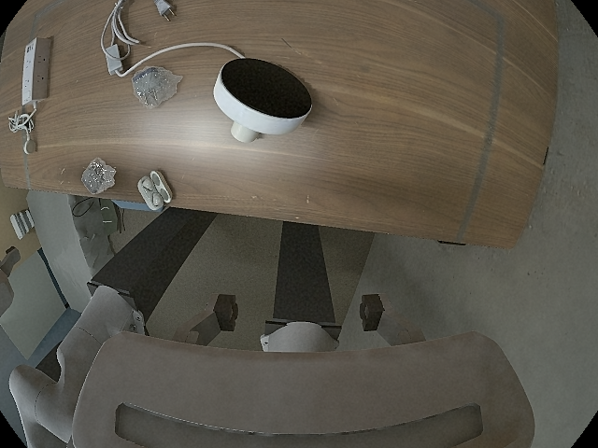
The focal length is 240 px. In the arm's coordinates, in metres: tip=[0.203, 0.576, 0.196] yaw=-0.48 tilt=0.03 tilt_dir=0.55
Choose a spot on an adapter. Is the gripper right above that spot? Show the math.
Adapter: pixel (148, 91)
Where the gripper would land: (296, 187)
Offset right in the image ≈ -0.221 m
Offset up in the image ≈ 0.169 m
Image right, in the arm's axes = (cos(yaw), sin(yaw)) = (cos(-0.48), sin(-0.48)) = (0.887, -0.462)
Image up, in the arm's axes = (-sin(yaw), cos(yaw)) = (0.462, 0.887)
Move = offset right × image right + offset up × image up = -0.221 × (0.887, -0.462) + 0.169 × (0.462, 0.887) = (-0.118, 0.252) m
New position = tip + move = (0.203, 0.576) + (-0.118, 0.252) = (0.085, 0.828) m
Length of the move = √((-0.118)² + 0.252²) = 0.278 m
Lined up (within 0.02 m)? 0.278 ≥ 0.02, so no
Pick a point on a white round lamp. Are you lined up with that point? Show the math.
White round lamp: pixel (267, 95)
Where the gripper would land: (296, 187)
Offset right in the image ≈ -0.032 m
Offset up in the image ≈ 0.133 m
Image right, in the arm's axes = (cos(yaw), sin(yaw)) = (cos(-0.48), sin(-0.48)) = (0.887, -0.462)
Image up, in the arm's axes = (-sin(yaw), cos(yaw)) = (0.462, 0.887)
Move = offset right × image right + offset up × image up = -0.032 × (0.887, -0.462) + 0.133 × (0.462, 0.887) = (0.033, 0.133) m
New position = tip + move = (0.203, 0.576) + (0.033, 0.133) = (0.236, 0.709) m
Length of the move = √(0.033² + 0.133²) = 0.137 m
Lined up (within 0.02 m)? 0.137 ≥ 0.02, so no
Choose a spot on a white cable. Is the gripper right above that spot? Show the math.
White cable: pixel (123, 39)
Where the gripper would land: (296, 187)
Offset right in the image ≈ -0.258 m
Offset up in the image ≈ 0.262 m
Image right, in the arm's axes = (cos(yaw), sin(yaw)) = (cos(-0.48), sin(-0.48)) = (0.887, -0.462)
Image up, in the arm's axes = (-sin(yaw), cos(yaw)) = (0.462, 0.887)
Move = offset right × image right + offset up × image up = -0.258 × (0.887, -0.462) + 0.262 × (0.462, 0.887) = (-0.108, 0.352) m
New position = tip + move = (0.203, 0.576) + (-0.108, 0.352) = (0.095, 0.928) m
Length of the move = √((-0.108)² + 0.352²) = 0.368 m
Lined up (within 0.02 m)? 0.368 ≥ 0.02, so no
